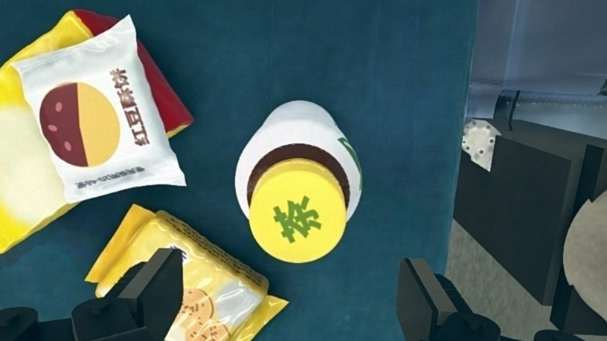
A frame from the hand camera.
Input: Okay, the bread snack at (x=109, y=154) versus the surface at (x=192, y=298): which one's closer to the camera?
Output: The bread snack at (x=109, y=154).
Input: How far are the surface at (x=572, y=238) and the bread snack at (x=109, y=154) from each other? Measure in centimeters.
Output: 37.2 cm.
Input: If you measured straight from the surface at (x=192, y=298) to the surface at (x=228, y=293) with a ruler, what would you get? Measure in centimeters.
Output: 3.2 cm.
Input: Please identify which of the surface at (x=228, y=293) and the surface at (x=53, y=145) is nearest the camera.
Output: The surface at (x=53, y=145).
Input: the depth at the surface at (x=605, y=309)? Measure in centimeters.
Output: 37.3 cm.
